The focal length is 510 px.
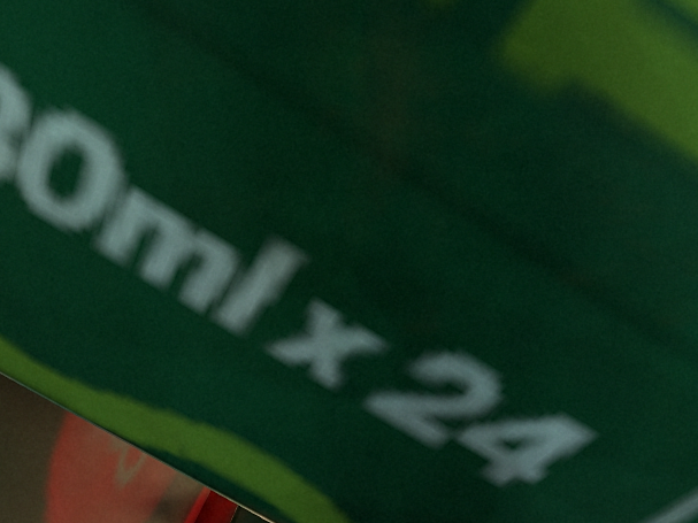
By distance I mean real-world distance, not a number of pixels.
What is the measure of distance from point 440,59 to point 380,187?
0.035 ft

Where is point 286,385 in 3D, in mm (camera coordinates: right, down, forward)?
(-7, 13, 54)

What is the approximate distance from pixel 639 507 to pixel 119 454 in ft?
0.33

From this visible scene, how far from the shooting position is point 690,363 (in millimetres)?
42

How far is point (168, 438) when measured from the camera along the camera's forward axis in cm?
6.3

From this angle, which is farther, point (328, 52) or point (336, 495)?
point (336, 495)

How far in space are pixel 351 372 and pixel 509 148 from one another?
0.087 feet

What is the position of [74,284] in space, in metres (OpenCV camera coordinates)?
(-0.029, 0.002, 0.054)

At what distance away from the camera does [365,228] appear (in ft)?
0.14

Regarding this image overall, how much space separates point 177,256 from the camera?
49 mm

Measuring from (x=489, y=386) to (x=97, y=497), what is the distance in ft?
0.31

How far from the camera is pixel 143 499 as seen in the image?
125mm

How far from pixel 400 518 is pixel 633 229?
43 mm

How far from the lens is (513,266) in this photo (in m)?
0.04

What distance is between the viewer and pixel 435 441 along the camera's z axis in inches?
2.09

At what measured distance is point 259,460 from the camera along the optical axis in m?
0.06

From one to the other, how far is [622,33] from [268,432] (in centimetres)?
5.1

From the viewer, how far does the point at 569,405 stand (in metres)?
0.05

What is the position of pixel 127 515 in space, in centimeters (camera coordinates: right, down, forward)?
(-5.2, 5.9, 11.9)
